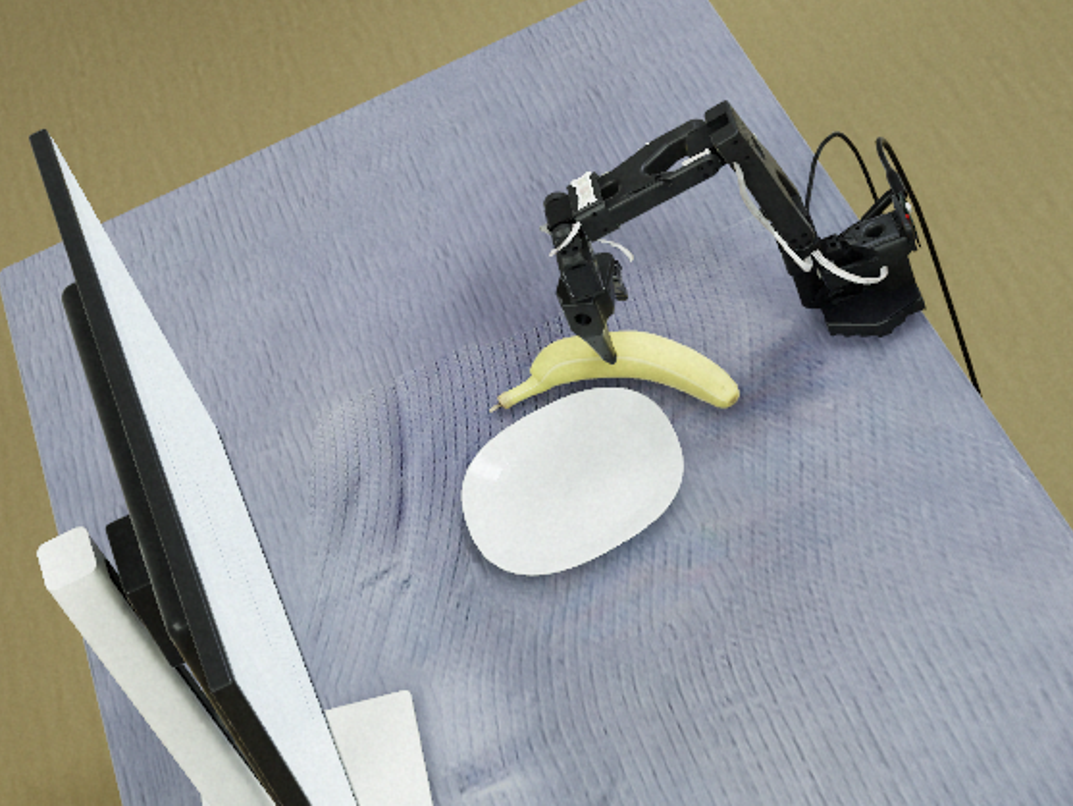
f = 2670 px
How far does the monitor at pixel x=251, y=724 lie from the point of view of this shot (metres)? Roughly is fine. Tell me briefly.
1.6 m.
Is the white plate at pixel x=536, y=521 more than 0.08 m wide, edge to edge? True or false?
true
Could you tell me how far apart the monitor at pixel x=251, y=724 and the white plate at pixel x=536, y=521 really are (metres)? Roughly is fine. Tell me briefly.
Just about 0.8 m.
